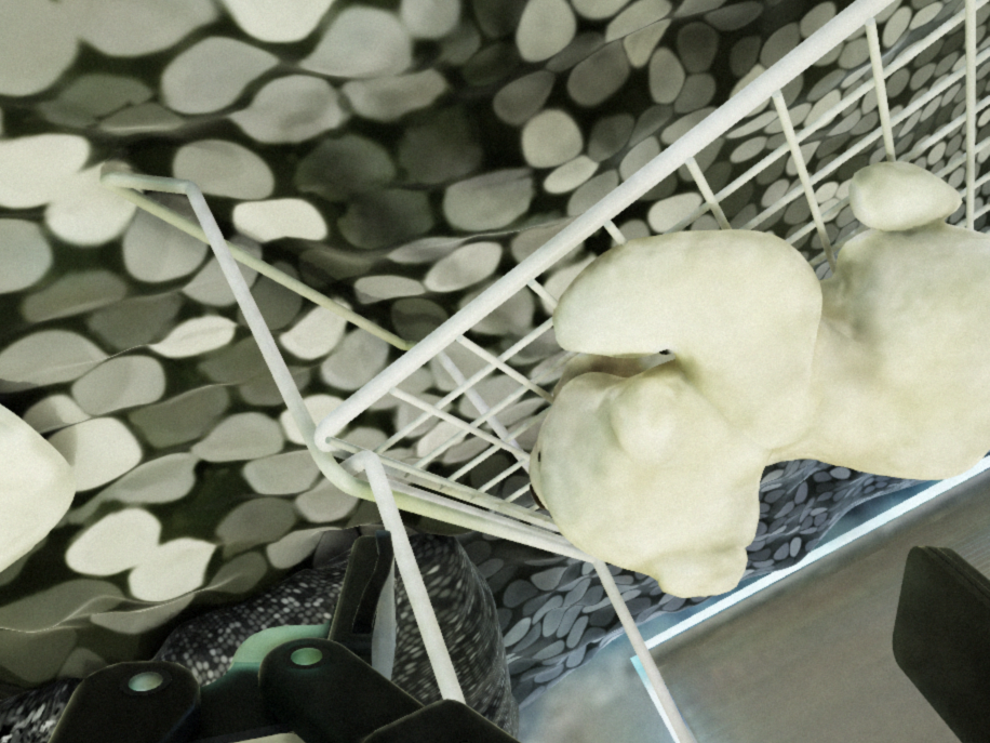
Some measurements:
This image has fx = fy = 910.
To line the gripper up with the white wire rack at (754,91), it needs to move 1.8 inches right.
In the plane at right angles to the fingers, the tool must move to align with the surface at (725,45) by 3.6 inches right and 4.7 inches up.
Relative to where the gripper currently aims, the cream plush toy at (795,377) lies 2.6 inches right and 0.3 inches up.
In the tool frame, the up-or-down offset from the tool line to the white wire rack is 3.4 inches up.
